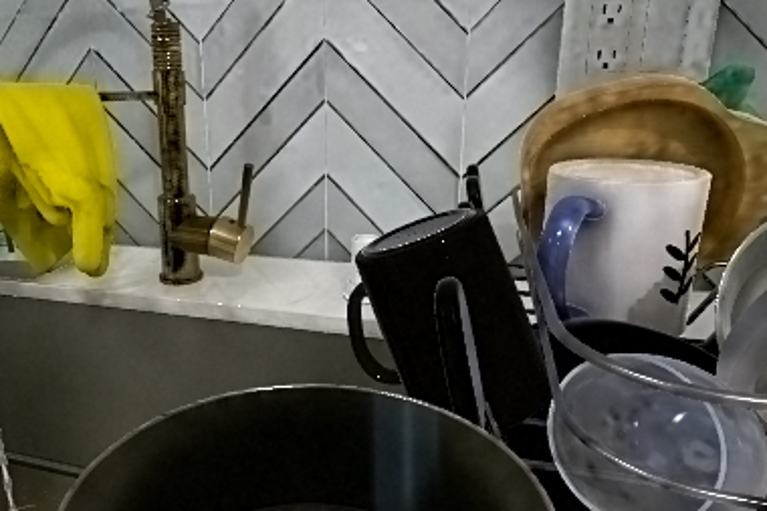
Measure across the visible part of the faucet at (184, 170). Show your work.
Actual size ≈ 27.1 cm
Edges: (178, 22), (189, 284)
Apparent size = √((189 - 178)² + (284 - 22)²) = 262 px
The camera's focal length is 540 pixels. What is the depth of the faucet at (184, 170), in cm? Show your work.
Distance = focal length × actual size / apparent size = 540 × 27.1 / 262 = 55.9 cm
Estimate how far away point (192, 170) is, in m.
0.675
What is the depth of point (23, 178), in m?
0.444
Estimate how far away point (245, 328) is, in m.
0.536
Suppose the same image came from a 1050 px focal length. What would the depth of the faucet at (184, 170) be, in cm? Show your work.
Distance = focal length × actual size / apparent size = 1050 × 27.1 / 262 = 108.6 cm
